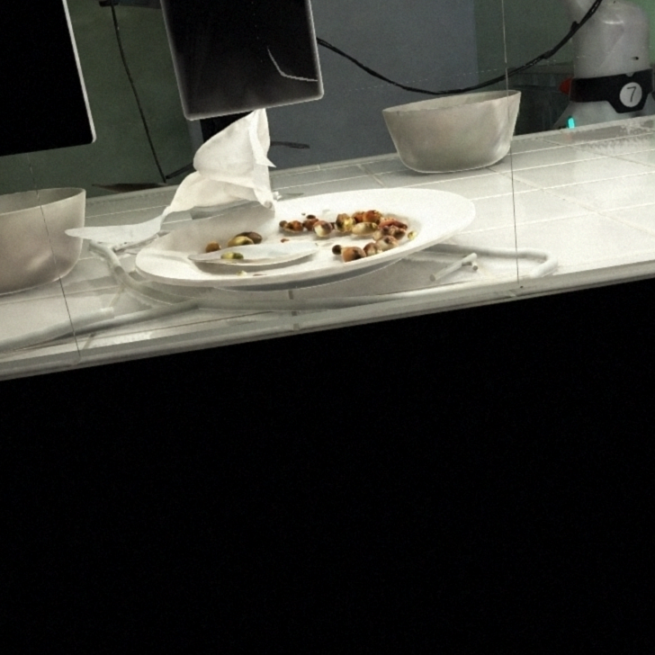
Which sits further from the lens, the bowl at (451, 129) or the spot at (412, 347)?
I'd go with the bowl at (451, 129).
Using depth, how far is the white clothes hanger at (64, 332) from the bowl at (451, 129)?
It comes to 48.2 cm.
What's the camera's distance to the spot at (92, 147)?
Approximately 288.6 cm.
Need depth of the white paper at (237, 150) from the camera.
Estimated at 47.7 cm.
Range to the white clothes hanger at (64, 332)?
The white clothes hanger at (64, 332) sits about 39.4 cm away.
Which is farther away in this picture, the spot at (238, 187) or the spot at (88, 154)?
That would be the spot at (88, 154).
